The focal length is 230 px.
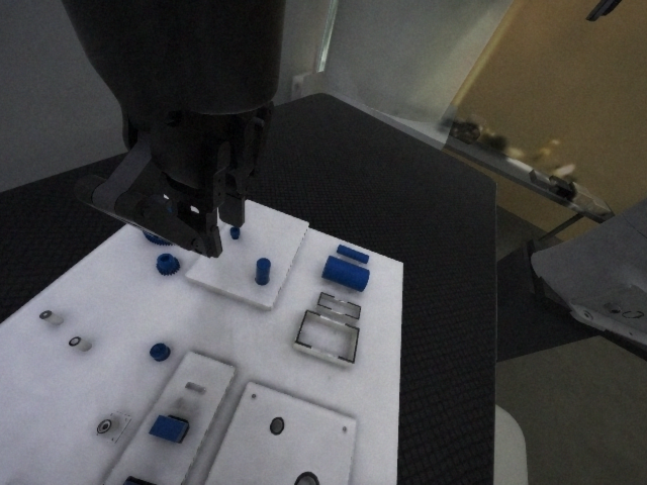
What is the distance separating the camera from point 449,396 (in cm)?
26.8

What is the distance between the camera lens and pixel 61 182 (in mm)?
319

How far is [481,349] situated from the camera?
1.046 feet

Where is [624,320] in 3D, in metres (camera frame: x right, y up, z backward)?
(0.515, -0.135, -0.389)

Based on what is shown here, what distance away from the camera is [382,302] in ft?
1.044

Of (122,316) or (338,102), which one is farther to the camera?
(338,102)

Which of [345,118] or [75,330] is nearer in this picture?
[75,330]

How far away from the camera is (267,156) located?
47.9 centimetres

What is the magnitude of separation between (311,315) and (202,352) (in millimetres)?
117

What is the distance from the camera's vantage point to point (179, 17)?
0.218ft

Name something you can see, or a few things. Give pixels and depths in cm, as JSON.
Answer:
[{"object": "large blue cylinder", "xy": [335, 272], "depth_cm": 29.7}]

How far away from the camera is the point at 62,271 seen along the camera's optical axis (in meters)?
0.250

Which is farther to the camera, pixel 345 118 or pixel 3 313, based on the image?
pixel 345 118

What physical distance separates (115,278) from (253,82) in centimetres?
27.9

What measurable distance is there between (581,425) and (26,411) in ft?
5.987

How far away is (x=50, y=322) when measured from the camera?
208mm

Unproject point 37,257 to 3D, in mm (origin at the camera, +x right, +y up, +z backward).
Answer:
(-317, -17, -253)

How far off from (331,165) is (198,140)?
0.434 metres
